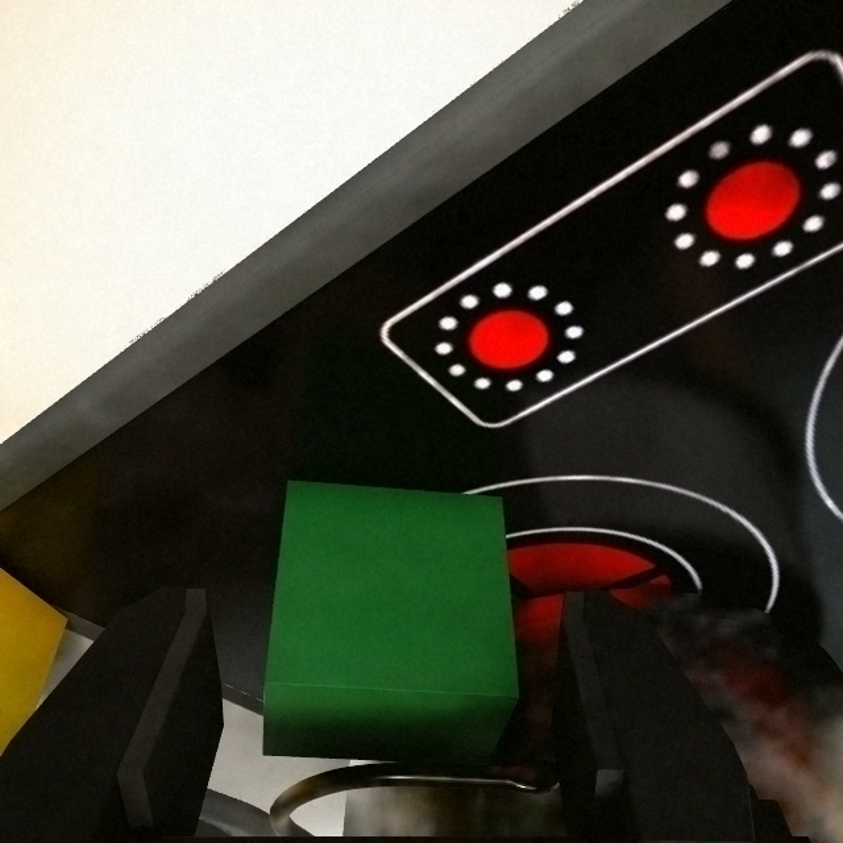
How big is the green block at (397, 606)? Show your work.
True span ≈ 4.5 cm
Opposite edges: (387, 761), (406, 488)
Span in pixels = √((406 − 387)² + (761 − 488)²) = 274 px
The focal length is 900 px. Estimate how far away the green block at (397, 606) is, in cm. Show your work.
Distance = focal length × true span / span in pixels = 900 × 4.5 / 274 = 14.8 cm
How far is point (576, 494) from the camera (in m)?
0.16
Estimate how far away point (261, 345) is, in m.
0.13
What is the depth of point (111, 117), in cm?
10.8
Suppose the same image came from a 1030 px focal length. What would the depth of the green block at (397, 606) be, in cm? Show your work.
Distance = focal length × true span / span in pixels = 1030 × 4.5 / 274 = 16.9 cm
